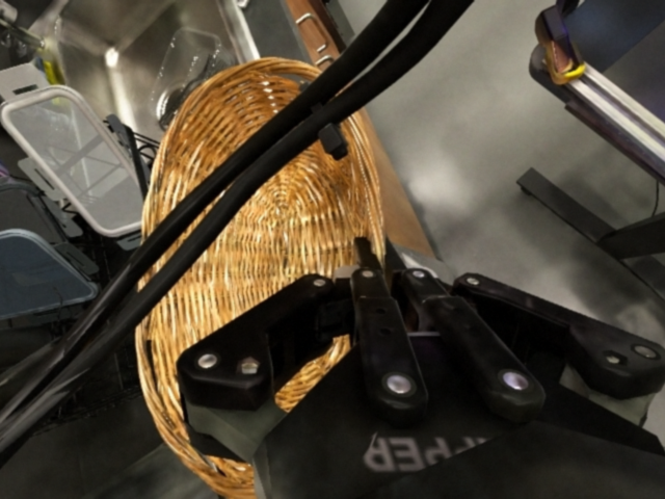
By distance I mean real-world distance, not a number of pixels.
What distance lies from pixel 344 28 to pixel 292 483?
1.49 m

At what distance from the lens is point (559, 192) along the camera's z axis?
3.308 ft

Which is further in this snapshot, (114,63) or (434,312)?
(114,63)

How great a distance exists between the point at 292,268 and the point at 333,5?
4.160 ft

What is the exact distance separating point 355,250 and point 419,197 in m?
1.14

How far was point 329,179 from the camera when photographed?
0.22 metres

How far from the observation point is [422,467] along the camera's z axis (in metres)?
0.06

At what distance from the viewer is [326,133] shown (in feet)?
0.23

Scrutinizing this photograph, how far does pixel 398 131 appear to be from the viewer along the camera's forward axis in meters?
1.29

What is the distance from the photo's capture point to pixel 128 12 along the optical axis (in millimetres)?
755

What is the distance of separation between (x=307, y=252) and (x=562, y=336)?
143 mm

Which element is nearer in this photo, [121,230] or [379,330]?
[379,330]

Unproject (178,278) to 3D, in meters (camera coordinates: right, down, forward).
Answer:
(-0.036, 0.007, 0.081)

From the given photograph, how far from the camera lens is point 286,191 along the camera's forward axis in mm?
226

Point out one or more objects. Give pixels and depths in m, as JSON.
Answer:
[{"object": "plastic lid", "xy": [105, 183], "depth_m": 0.424}]

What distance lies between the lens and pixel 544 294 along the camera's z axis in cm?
107.0

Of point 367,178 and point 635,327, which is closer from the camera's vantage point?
point 367,178

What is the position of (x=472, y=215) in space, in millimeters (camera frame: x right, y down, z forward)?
(463, -113, 1169)
